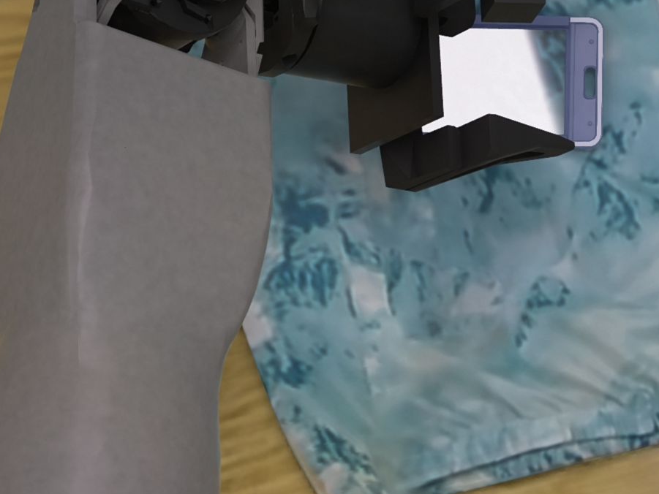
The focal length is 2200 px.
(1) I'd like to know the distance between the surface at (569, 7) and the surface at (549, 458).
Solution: roughly 229mm
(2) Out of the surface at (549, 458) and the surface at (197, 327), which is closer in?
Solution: the surface at (197, 327)
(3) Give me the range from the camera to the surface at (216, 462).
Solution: roughly 856mm
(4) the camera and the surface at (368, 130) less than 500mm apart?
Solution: no
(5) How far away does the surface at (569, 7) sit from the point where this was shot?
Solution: roughly 1118mm
